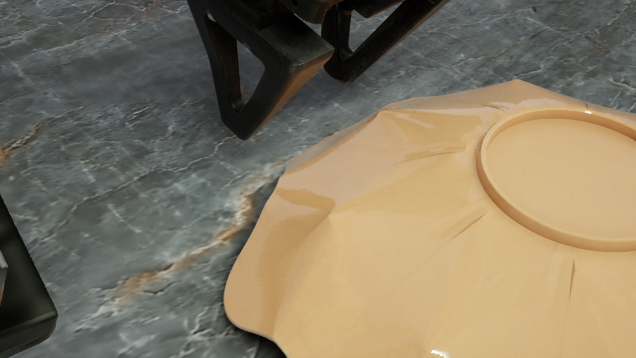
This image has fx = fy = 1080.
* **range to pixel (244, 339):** 0.408 m
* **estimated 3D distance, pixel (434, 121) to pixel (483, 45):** 0.172 m
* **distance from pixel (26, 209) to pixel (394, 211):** 0.163 m
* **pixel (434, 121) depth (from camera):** 0.423 m
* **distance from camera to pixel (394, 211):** 0.385 m
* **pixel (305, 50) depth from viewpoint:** 0.393 m
